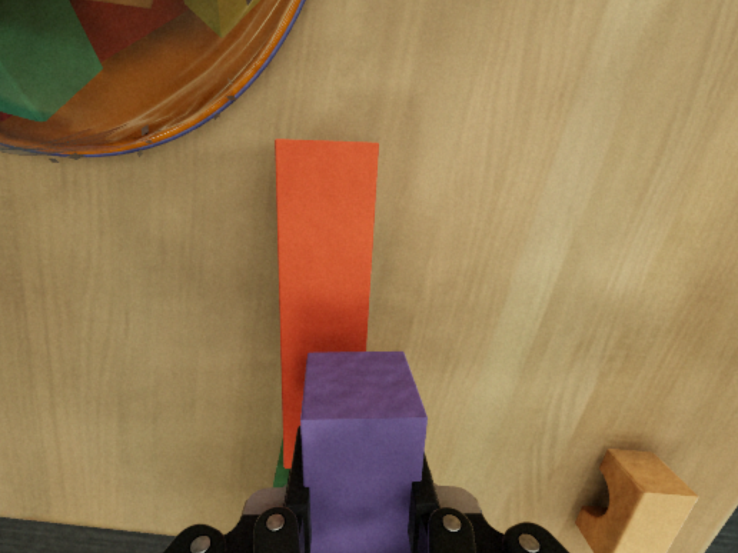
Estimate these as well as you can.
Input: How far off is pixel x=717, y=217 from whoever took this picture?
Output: 0.233 m.
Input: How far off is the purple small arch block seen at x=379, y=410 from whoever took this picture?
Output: 0.111 m.
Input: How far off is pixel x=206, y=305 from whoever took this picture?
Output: 0.226 m.
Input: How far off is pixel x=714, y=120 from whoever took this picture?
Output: 0.215 m.
